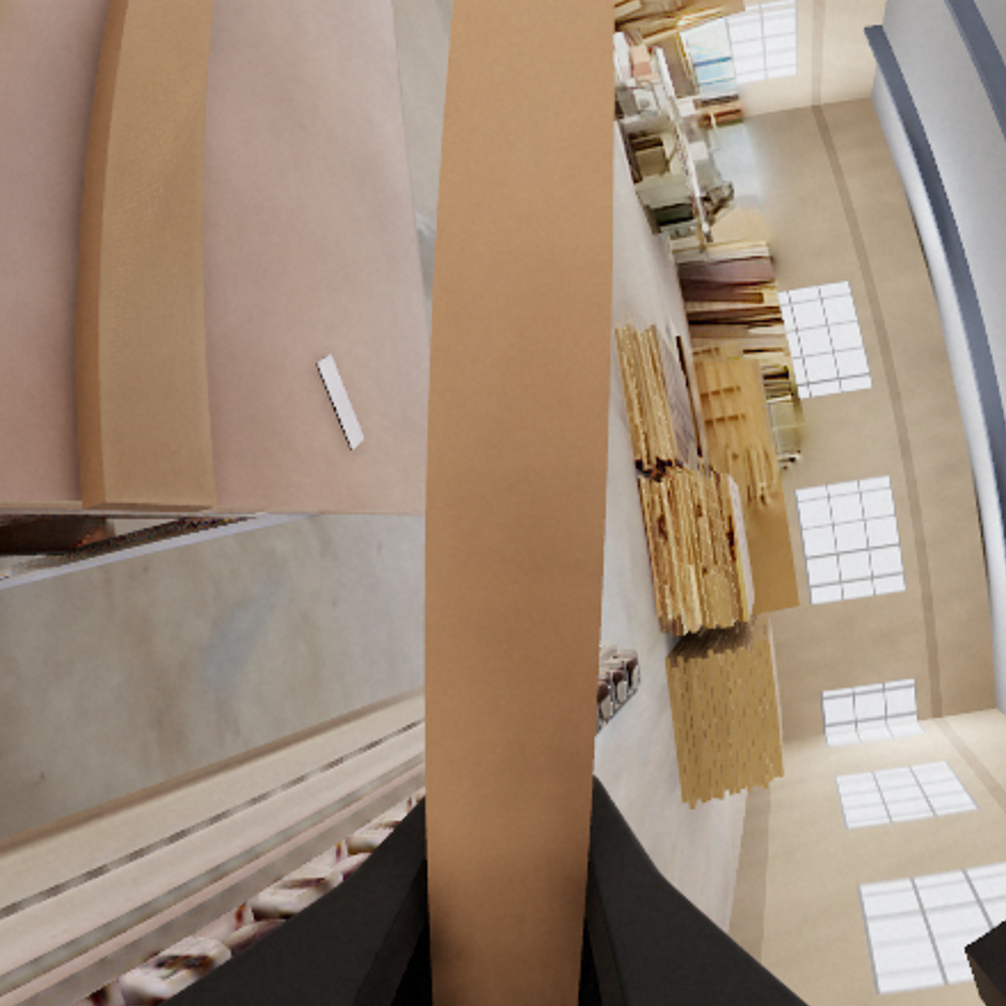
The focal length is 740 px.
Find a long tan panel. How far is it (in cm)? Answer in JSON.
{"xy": [538, 124], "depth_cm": 6.9}
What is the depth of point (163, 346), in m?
0.332
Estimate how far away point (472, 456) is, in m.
0.073
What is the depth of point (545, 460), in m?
0.073
